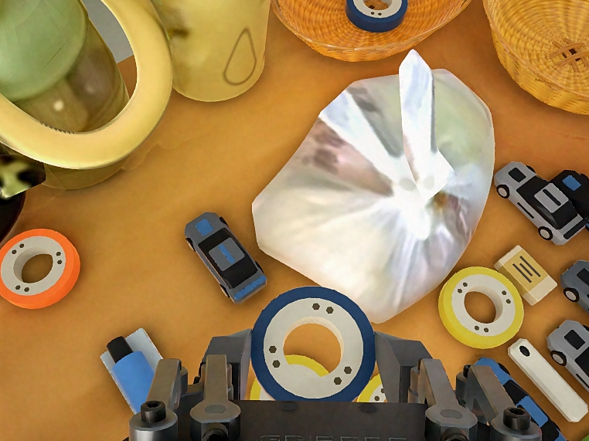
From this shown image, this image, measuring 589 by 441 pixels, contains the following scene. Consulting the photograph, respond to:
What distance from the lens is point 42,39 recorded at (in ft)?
0.98

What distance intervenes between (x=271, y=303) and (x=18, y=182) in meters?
0.19

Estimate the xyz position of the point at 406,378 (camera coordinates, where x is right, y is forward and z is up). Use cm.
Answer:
(3.5, 17.0, -5.0)

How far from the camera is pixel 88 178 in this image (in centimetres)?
37.9

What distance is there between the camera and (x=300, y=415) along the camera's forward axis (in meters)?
0.13

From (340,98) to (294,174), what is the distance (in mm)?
84

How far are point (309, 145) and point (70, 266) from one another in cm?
18.0

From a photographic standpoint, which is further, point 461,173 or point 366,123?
point 366,123

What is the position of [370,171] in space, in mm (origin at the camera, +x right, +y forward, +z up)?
(48, 338, 31)

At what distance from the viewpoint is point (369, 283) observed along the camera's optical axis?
1.083 feet

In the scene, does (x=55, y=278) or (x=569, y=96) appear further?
(x=569, y=96)

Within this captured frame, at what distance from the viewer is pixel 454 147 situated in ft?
1.13

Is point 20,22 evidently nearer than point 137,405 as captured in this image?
Yes

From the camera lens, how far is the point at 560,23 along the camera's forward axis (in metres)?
0.47

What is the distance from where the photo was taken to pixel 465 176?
1.126ft

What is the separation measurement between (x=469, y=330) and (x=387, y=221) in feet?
0.30

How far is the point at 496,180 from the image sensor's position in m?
0.39
